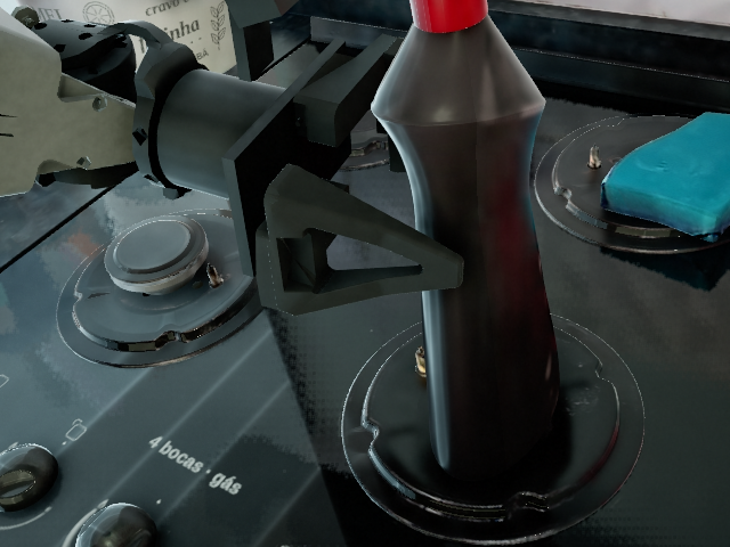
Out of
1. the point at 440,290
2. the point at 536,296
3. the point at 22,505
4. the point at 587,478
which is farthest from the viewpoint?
the point at 22,505

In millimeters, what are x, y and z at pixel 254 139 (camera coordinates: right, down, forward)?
(-45, -55, 355)

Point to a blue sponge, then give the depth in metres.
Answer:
[658, 178], 0.541 metres

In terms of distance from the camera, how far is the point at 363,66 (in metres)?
0.395

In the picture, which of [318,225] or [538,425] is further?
[538,425]

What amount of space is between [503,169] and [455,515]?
7.07 inches

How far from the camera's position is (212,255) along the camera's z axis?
60.1 cm

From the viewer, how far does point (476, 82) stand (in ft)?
0.986

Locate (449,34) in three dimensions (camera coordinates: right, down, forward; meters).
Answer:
(0.030, -0.084, 0.302)

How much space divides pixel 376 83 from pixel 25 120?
0.156 m

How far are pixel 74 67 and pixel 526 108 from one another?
221 mm

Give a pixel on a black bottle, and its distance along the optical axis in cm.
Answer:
(452, 62), 30.1 cm

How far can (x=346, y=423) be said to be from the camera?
473 millimetres

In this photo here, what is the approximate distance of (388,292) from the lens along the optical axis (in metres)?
0.353

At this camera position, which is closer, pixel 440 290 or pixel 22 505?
pixel 440 290

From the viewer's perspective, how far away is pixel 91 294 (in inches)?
23.19

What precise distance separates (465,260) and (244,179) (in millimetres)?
96

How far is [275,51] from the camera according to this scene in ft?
2.753

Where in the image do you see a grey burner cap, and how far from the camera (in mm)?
(156, 253), 567 mm

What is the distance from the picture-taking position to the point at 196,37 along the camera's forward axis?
30.77 inches
